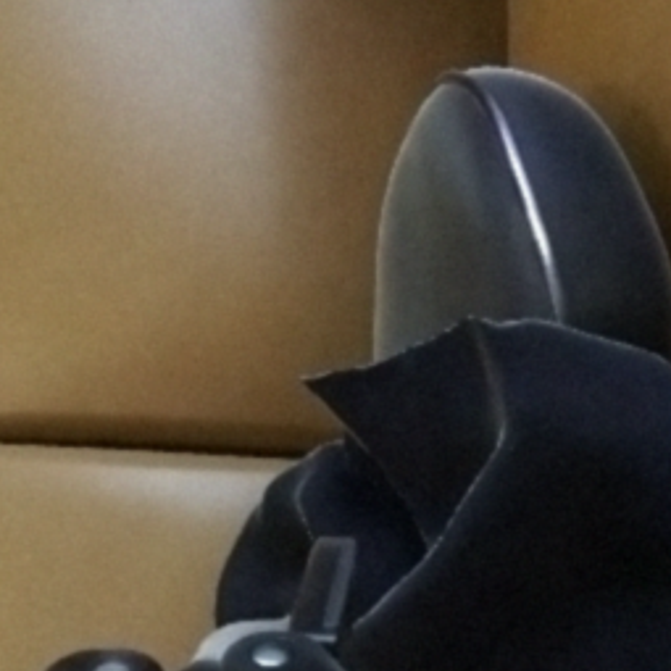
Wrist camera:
Q1. Looking from the camera, how much further away is point (1, 235) than point (653, 188)? [inches] Return JSON.
A1. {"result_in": 7.0}

Q2. Please compare point (669, 448) and point (274, 201) and say which is nearer to the camera. Return JSON.
A2. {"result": "point (669, 448)"}

Q3. Depth reading at point (638, 422)? [inches] Return JSON.
A3. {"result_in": 7.8}

Q4. What is the depth value of point (651, 282)? [inches] Return JSON.
A4. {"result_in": 10.8}

Q5. I need to know if point (467, 648) is closer than 15 inches to the camera. Return JSON.
A5. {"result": true}

Q6. How far off is point (1, 235) from point (651, 282)? [inches] Return JSON.
A6. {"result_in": 14.8}

